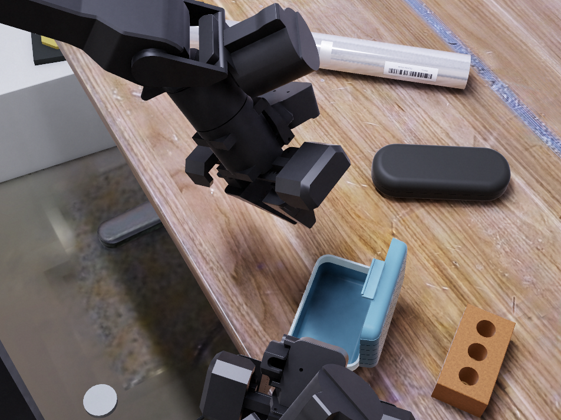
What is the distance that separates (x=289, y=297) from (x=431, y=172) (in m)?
0.222

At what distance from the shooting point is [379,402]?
0.625 metres

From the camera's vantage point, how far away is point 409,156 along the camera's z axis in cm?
96.9

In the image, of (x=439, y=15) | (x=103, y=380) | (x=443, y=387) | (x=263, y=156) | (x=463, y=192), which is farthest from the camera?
(x=103, y=380)

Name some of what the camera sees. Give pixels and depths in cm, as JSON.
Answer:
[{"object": "black glasses case", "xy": [441, 175], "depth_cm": 95.4}, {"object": "light blue hinged box", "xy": [329, 303], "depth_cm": 89.0}, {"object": "brown brick", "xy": [471, 362], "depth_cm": 82.1}]

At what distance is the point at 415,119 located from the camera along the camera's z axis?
104.7 cm

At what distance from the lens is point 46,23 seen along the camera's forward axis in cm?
63.8

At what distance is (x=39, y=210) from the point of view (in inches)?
78.74

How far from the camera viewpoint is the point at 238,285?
903 millimetres

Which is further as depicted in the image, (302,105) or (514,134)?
(514,134)

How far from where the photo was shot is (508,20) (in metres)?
1.157

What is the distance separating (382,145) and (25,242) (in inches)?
46.51

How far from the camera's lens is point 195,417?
5.634 ft

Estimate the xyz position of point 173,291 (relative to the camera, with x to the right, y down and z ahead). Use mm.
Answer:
(-240, 184, 1884)

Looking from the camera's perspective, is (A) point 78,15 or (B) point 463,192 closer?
(A) point 78,15

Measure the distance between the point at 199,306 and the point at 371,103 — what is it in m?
0.926

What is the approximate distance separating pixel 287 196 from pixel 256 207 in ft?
0.789

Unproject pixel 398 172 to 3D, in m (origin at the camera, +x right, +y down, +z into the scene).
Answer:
(0.136, -0.044, 0.955)
